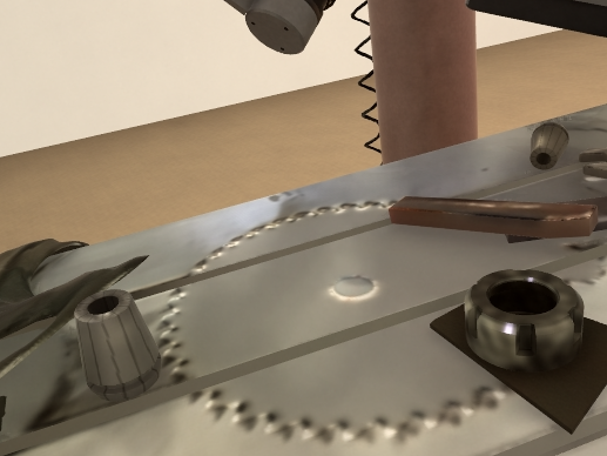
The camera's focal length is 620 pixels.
For this image, is the small collet at (548, 138) less than 700 millimeters away from the camera? (Y/N)
Y.
From the collet nut at (489, 314), how far is the surface at (539, 279)?
32 millimeters.
What's the camera's distance to the surface at (465, 335)?
264 millimeters.
farther from camera: the reddish-brown bar at (499, 220) than the collet nut at (489, 314)? (Y/N)
Y.
